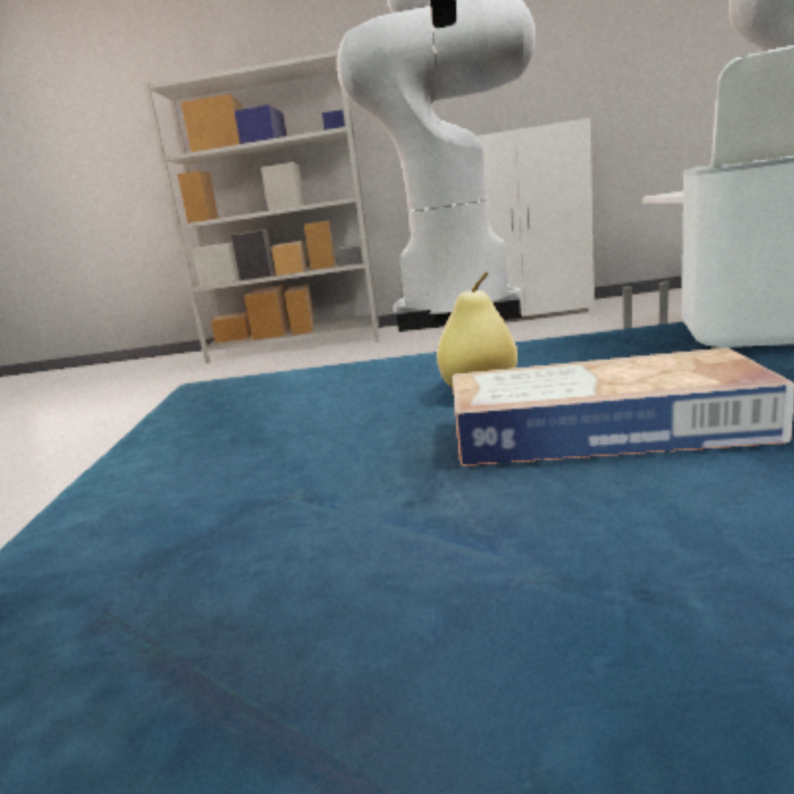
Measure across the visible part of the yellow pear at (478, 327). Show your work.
Actual size ≈ 5.5 cm
Edge pixels: (440, 340), (502, 320)
Size in the image = √((502 - 440)² + (340 - 320)²) = 65 px
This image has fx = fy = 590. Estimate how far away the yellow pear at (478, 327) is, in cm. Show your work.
Distance from the camera = focal length · actual size / size in the image = 590 · 5.5 / 65 = 49.9 cm
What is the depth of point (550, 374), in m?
0.437
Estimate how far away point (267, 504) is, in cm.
38.9
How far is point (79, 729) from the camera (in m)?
0.230
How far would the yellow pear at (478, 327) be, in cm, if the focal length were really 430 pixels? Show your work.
Distance from the camera = focal length · actual size / size in the image = 430 · 5.5 / 65 = 36.4 cm
